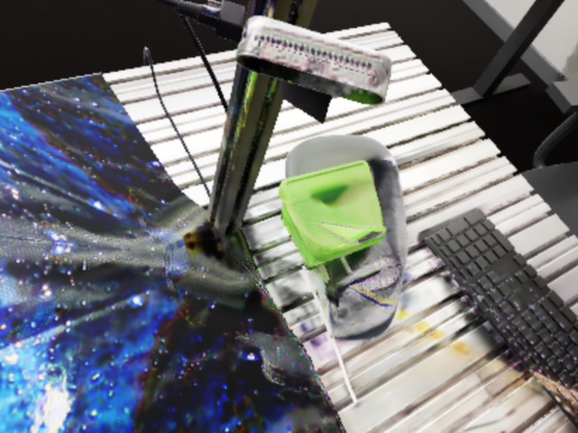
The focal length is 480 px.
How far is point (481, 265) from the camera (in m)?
0.64
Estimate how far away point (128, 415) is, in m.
0.46
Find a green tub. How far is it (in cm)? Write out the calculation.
Pixel: (338, 194)
Opposite edges: (285, 228), (378, 202)
Apparent span = √((378 − 285)² + (228 − 202)²) = 97 px
Real span ≈ 11.7 cm
Depth = focal length × real span / apparent span = 480 × 11.7 / 97 = 57.9 cm
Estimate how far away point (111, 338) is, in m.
0.50
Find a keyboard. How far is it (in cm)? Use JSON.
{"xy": [526, 319], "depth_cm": 60.5}
